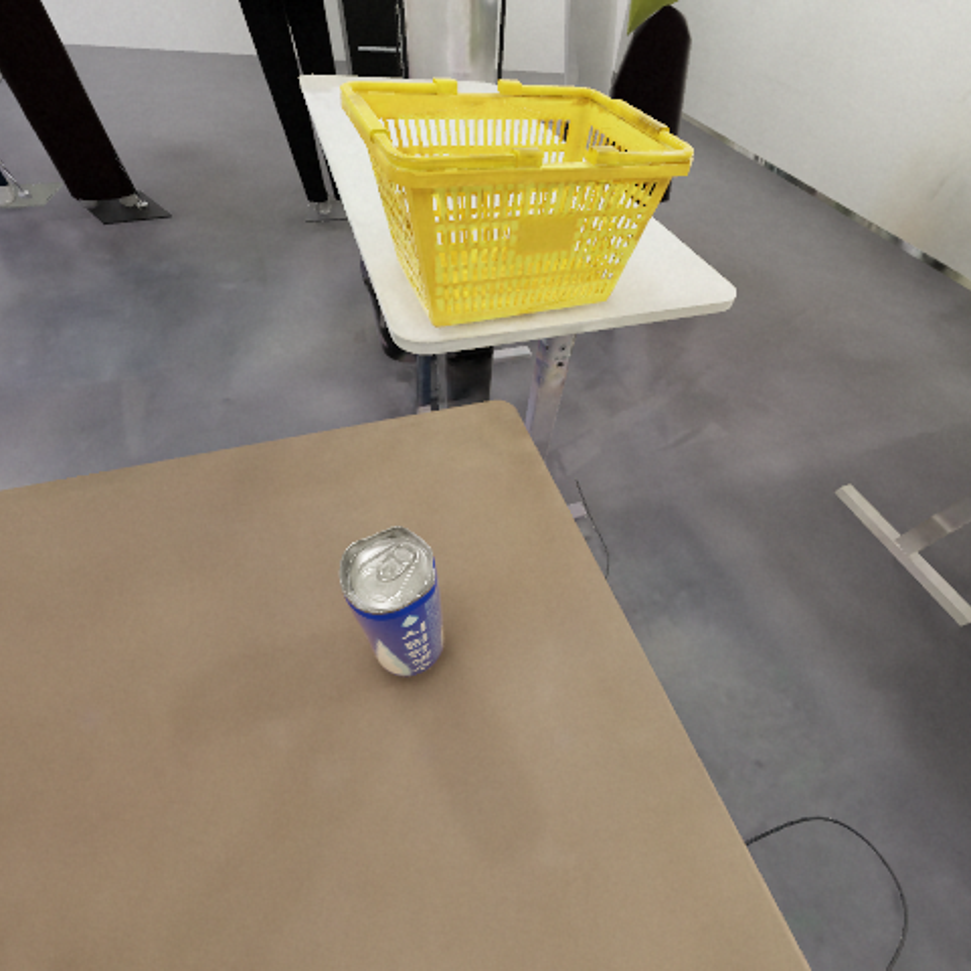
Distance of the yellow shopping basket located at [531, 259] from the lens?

about 526 millimeters

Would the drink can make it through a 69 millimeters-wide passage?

yes

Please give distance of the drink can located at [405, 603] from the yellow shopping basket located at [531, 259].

about 453 millimeters

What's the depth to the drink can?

about 226 millimeters

